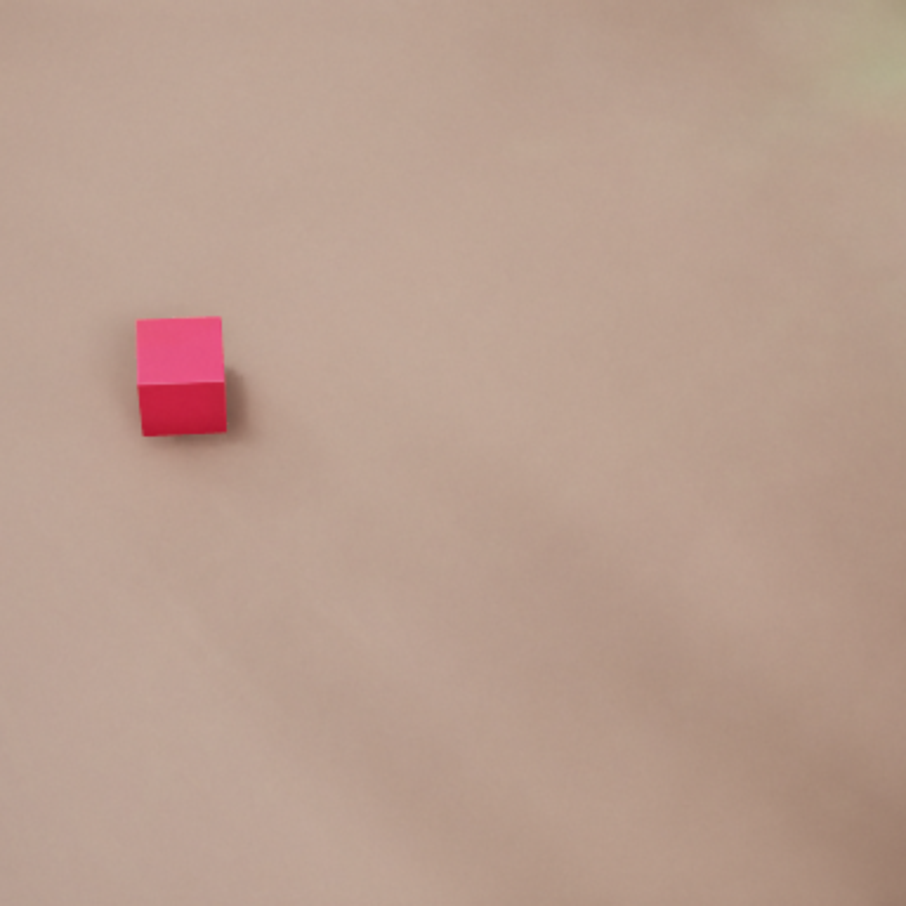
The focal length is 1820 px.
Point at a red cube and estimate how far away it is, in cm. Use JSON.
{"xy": [166, 381], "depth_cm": 73.8}
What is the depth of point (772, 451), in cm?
79.2
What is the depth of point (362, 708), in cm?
69.8
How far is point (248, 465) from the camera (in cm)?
76.0
